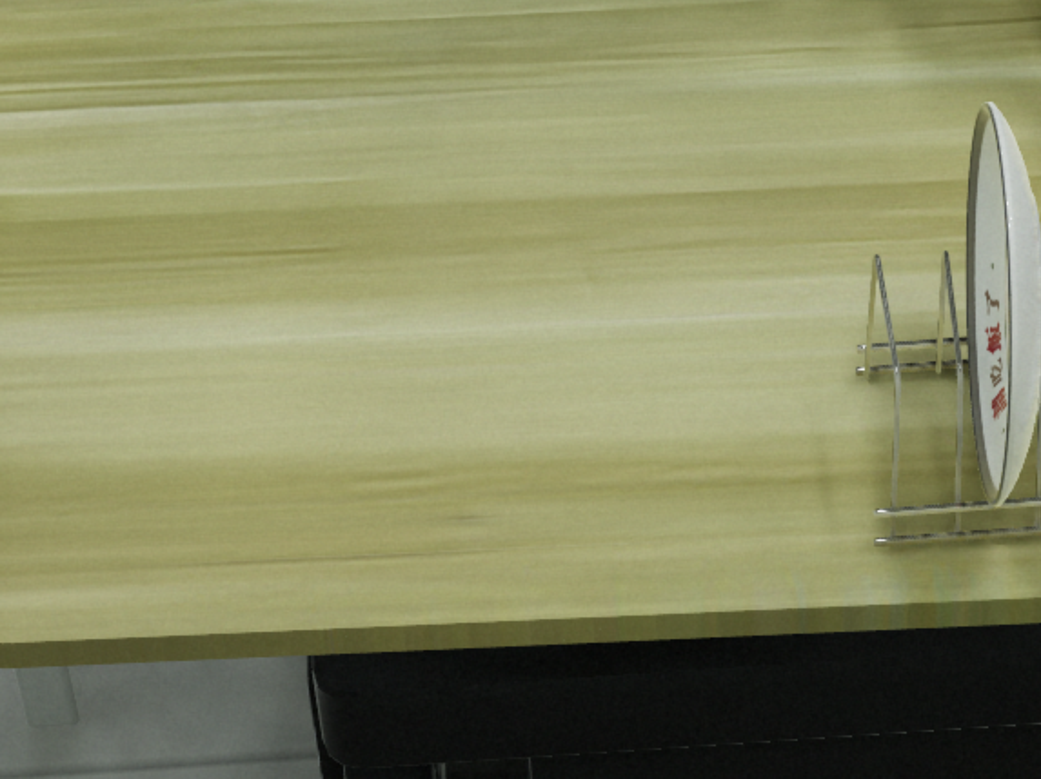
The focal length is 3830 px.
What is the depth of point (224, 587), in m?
1.714
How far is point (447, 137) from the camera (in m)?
1.915
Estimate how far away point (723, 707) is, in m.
2.289
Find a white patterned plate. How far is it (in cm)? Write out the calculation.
Pixel: (1011, 385)
Edges: (1005, 120), (1005, 498)
Size in the image = 498 − 120 = 378 px
Actual size ≈ 16.3 cm
Depth = focal length × actual size ÷ size in the image = 3830 × 16.3 ÷ 378 = 165.2 cm
